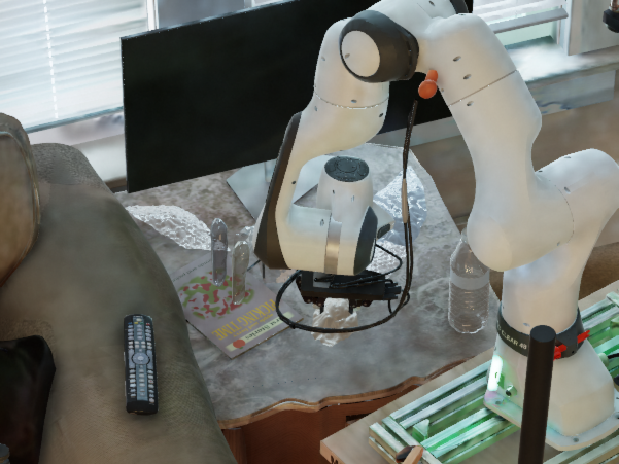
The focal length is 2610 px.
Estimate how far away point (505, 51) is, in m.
3.645
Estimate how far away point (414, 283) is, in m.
4.374
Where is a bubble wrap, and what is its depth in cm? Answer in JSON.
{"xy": [175, 225], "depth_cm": 449.2}
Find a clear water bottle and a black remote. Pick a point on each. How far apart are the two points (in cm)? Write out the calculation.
Clear water bottle: at (476, 276), depth ≈ 418.1 cm
Black remote: at (134, 366), depth ≈ 401.8 cm
Gap across the image ≈ 56.9 cm
Depth gap = 418.1 - 401.8 = 16.3 cm
Straight-line distance = √(gap across the image² + depth gap²) = √(56.9² + 16.3²) = 59.2 cm
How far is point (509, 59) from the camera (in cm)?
364.4
